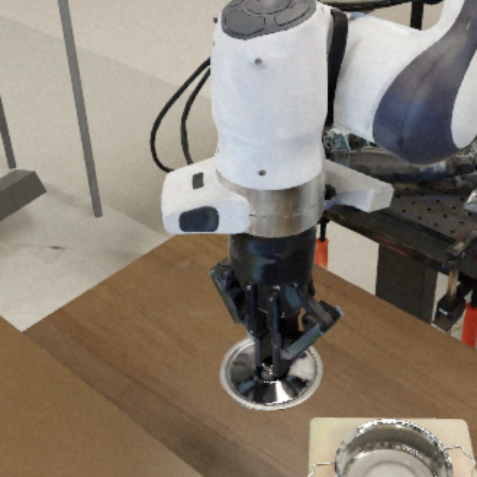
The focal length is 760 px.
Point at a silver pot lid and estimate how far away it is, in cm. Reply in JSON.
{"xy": [258, 383], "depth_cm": 70.9}
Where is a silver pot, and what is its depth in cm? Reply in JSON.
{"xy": [376, 450], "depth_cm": 68.6}
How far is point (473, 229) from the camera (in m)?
1.02
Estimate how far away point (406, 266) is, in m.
1.14
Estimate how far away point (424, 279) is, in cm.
113.1
